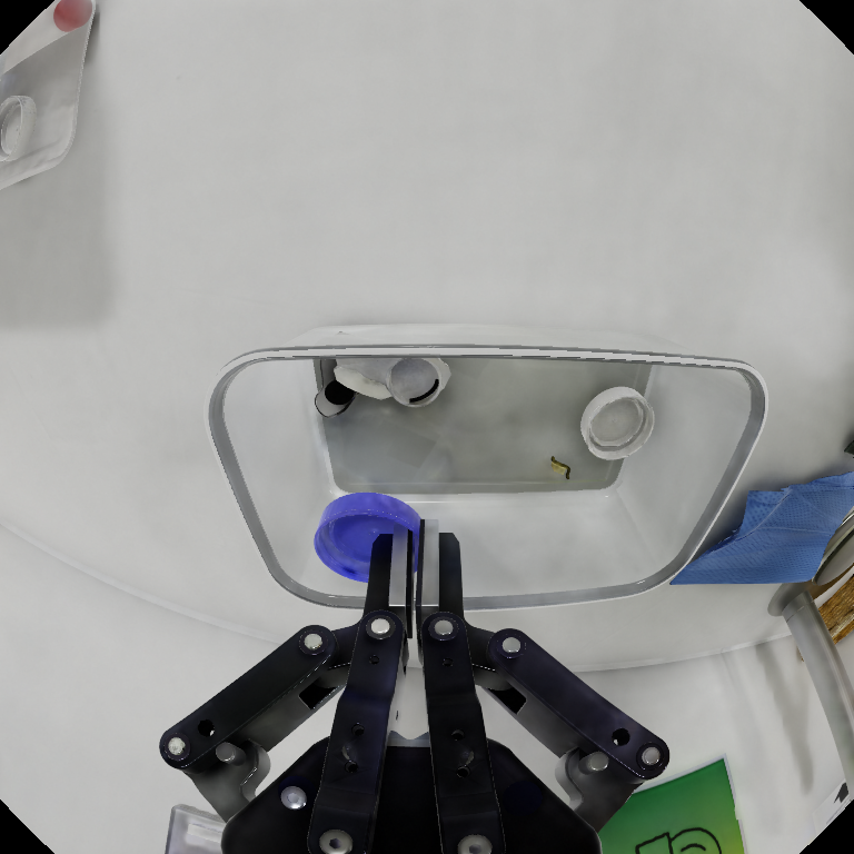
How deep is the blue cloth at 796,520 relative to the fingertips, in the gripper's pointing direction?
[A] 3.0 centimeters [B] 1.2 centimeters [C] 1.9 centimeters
A

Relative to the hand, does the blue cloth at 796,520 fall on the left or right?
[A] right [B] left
A

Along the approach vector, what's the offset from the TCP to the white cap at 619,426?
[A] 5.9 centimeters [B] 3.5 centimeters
B

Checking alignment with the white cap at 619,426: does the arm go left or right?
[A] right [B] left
A

